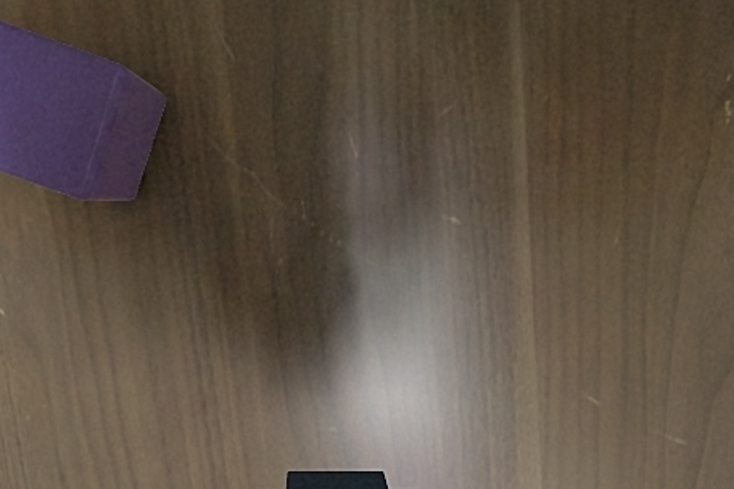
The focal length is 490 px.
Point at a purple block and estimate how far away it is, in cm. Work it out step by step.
Position in the image: (28, 102)
Endpoints: (36, 184), (83, 51)
Apparent size = sqrt((83 - 36)^2 + (184 - 51)^2) = 141 px
True size ≈ 4.1 cm
Depth = focal length * true size / apparent size = 490 * 4.1 / 141 = 14.2 cm
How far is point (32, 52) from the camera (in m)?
0.140
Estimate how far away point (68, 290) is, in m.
0.188
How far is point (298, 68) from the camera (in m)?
0.179
